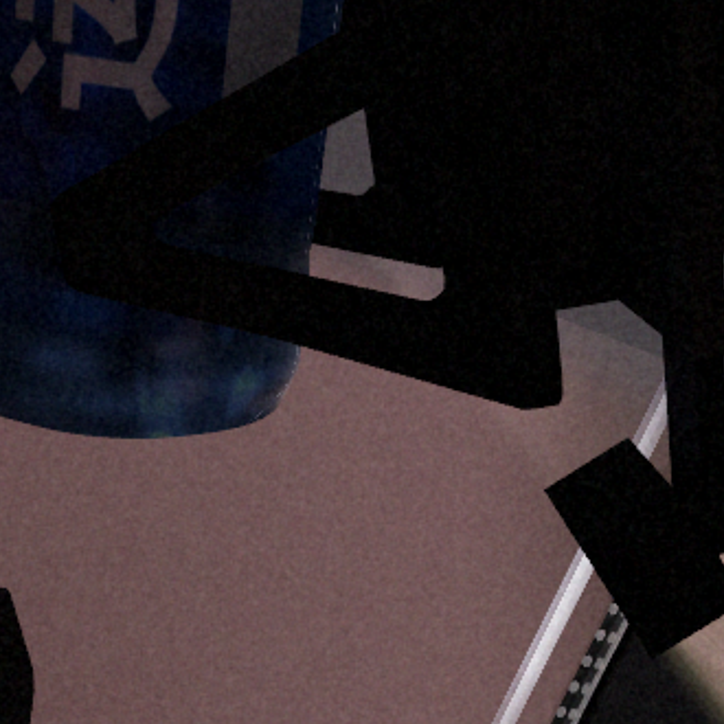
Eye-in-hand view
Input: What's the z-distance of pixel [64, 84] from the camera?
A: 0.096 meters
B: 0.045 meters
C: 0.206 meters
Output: C
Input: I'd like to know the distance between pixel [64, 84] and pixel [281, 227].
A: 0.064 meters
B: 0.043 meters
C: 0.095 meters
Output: B
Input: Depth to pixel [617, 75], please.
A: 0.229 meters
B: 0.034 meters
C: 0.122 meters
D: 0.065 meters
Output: A
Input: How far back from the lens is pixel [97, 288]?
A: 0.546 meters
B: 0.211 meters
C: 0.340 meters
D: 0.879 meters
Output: B
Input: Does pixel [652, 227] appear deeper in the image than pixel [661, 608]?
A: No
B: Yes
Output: A
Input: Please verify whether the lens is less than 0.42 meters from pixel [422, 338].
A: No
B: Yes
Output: B
